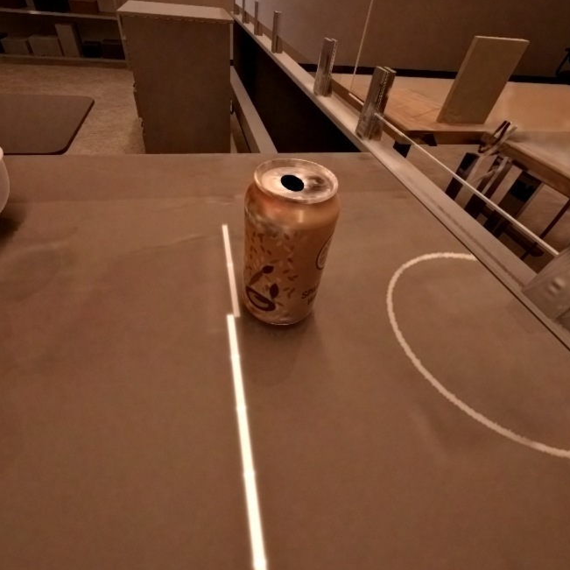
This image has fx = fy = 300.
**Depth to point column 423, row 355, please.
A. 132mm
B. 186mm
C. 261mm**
C

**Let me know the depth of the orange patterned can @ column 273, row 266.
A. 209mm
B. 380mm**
A

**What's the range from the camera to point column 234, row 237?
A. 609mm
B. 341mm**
B

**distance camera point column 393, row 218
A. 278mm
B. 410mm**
B

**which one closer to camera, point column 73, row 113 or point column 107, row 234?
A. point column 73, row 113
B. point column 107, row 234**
B

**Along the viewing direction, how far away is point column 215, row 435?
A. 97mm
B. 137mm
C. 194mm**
C

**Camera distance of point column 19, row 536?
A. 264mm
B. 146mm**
B

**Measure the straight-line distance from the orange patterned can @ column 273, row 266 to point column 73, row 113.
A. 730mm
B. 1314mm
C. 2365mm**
B

